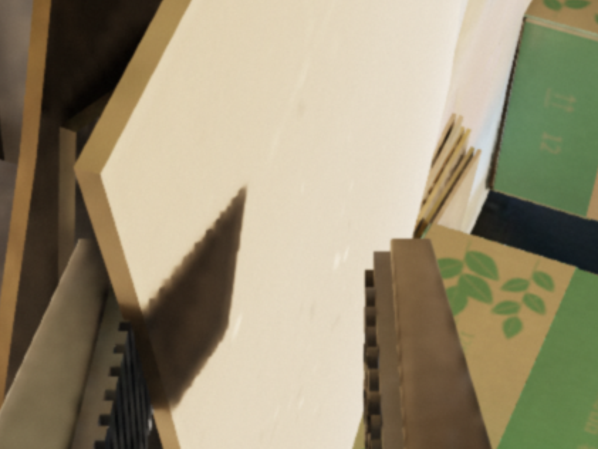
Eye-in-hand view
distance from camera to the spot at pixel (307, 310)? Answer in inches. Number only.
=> 10.1
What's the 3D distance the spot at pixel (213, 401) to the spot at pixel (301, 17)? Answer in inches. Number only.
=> 2.1
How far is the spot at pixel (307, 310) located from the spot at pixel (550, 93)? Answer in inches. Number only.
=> 40.5
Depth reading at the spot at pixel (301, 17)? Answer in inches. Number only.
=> 7.4
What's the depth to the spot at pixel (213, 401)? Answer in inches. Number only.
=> 8.0
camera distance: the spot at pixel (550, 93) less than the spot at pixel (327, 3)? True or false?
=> false
